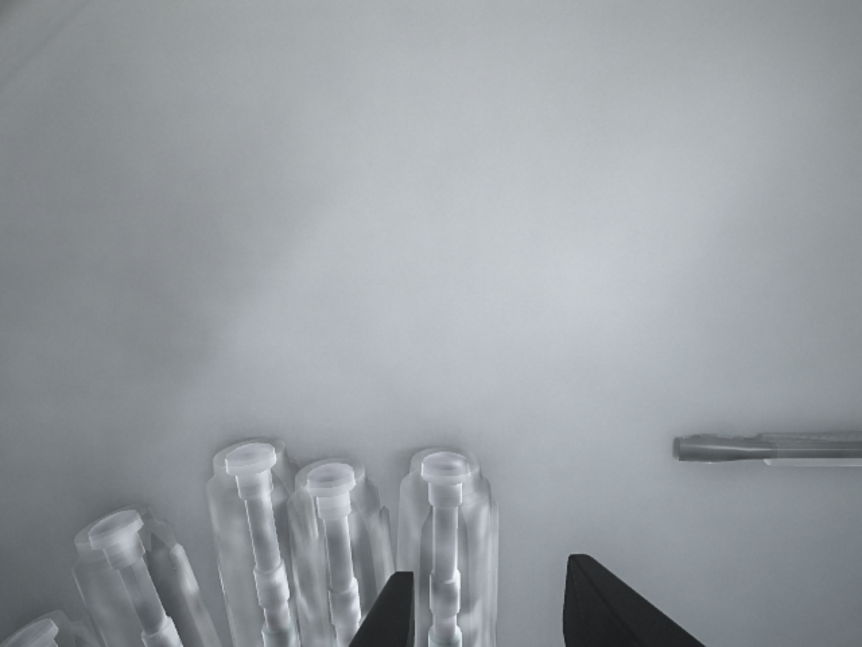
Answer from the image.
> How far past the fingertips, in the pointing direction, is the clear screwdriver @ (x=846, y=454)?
Approximately 2 centimetres
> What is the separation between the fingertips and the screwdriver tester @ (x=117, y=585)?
Approximately 6 centimetres
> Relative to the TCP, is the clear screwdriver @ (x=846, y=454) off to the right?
Yes
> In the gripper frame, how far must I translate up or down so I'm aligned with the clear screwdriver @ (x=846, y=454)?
Up: 1 centimetre
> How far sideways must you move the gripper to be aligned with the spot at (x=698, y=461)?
Right: 4 centimetres
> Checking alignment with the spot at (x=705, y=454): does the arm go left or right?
Right
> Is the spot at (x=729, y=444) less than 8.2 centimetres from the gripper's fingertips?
Yes
